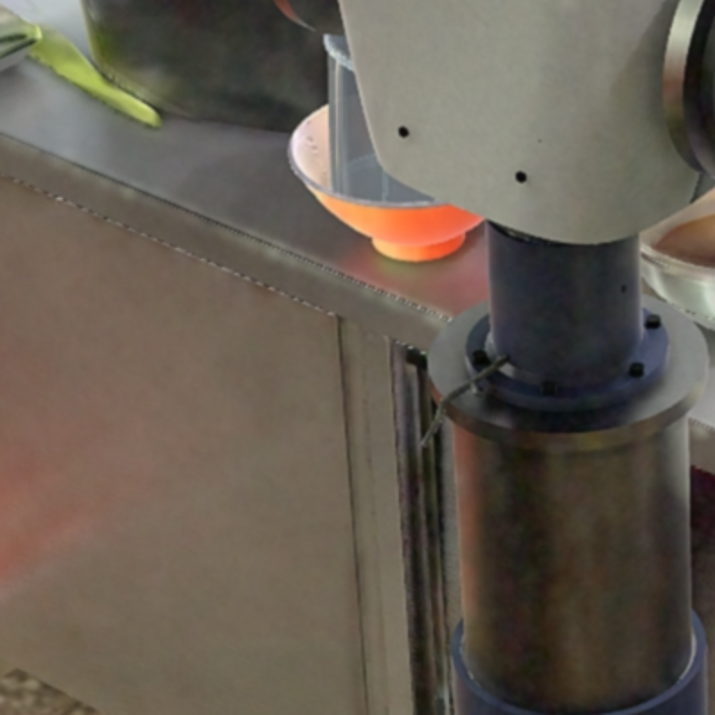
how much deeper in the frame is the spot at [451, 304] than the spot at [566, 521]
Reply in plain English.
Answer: Along the depth axis, the spot at [451, 304] lies beyond the spot at [566, 521] by 54 centimetres.
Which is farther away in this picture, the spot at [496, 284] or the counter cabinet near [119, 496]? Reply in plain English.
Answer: Given the spot at [496, 284] and the counter cabinet near [119, 496], the farther one from the lens is the counter cabinet near [119, 496].
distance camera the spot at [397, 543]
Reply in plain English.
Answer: The estimated depth of the spot at [397, 543] from the camera is 318 centimetres.
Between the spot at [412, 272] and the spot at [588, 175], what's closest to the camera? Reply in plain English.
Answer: In the comparison between the spot at [412, 272] and the spot at [588, 175], the closer to the camera is the spot at [588, 175].
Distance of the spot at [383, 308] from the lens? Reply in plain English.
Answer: The range from the camera to the spot at [383, 308] is 305 centimetres.
